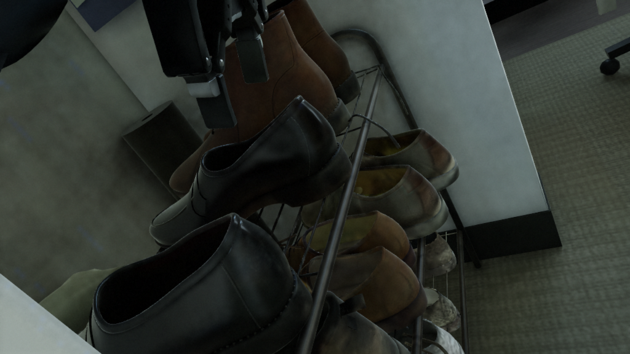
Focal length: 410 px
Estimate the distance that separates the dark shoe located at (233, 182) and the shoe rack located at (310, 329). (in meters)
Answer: Around 0.197 meters, point to point.
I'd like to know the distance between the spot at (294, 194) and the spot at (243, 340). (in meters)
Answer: 0.191 meters or so.
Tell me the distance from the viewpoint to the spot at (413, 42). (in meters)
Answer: I'd say 0.703 meters.
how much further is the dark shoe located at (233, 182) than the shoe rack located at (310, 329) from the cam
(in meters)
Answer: I'd say 0.139 meters.
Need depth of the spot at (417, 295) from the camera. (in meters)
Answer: Looks like 0.520 meters.
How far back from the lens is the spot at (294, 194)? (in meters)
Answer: Roughly 0.454 meters.
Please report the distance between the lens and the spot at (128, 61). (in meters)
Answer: Somewhere near 0.870 meters.
